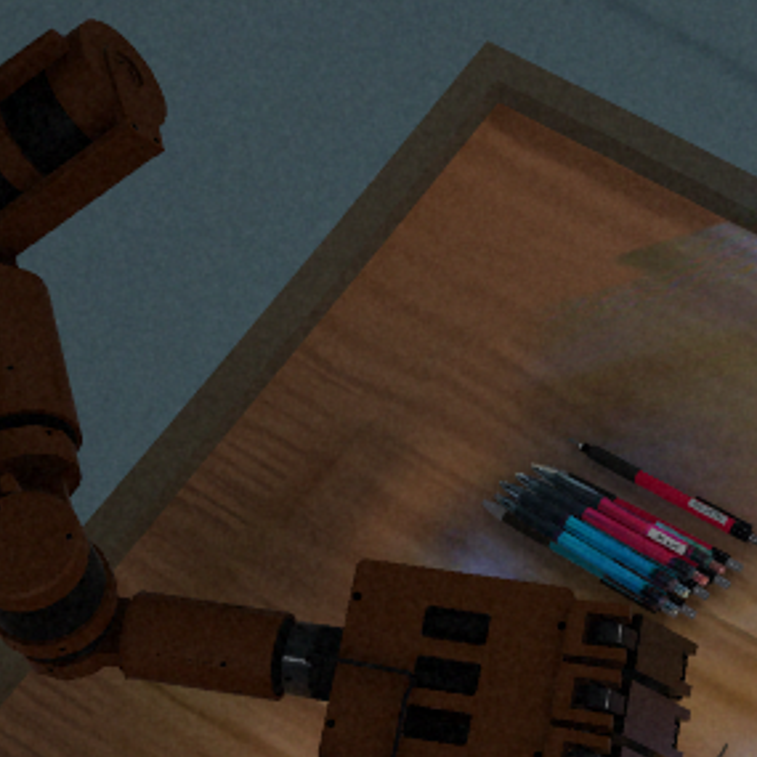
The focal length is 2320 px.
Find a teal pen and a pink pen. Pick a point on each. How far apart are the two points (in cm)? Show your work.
Teal pen: pixel (535, 503), depth: about 147.8 cm
Pink pen: pixel (559, 479), depth: about 148.6 cm
Difference in the image plane: about 2.2 cm
Depth difference = 148.6 - 147.8 = 0.8 cm
Straight-line distance = sqrt(difference in the image plane^2 + depth difference^2) = sqrt(2.2^2 + 0.8^2) = 2.3 cm
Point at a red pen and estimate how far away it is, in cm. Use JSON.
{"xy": [633, 474], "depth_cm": 149.5}
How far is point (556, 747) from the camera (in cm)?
123.9
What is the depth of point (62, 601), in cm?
123.5
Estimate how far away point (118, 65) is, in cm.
136.9
